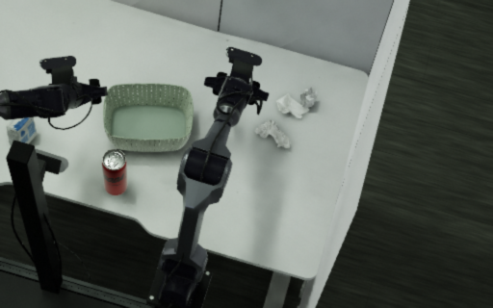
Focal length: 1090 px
The green basket seen at (136, 133) is approximately 0.2 m in width.
